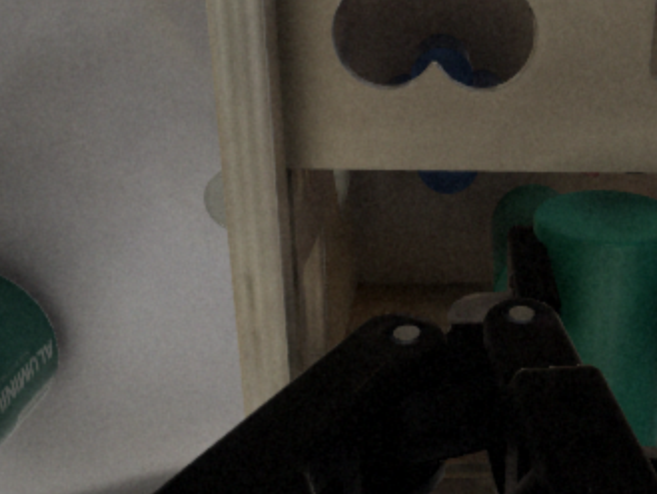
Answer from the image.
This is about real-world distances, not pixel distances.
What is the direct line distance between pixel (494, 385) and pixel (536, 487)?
0.029 m
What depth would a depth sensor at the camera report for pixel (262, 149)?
0.154 m
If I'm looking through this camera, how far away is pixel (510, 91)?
0.155 m
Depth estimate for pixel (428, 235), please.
0.290 m
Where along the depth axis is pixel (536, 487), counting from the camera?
0.092 m
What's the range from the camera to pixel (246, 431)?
0.102 m
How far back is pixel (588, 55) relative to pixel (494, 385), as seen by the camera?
0.030 m
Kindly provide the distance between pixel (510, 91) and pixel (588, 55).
0.017 m
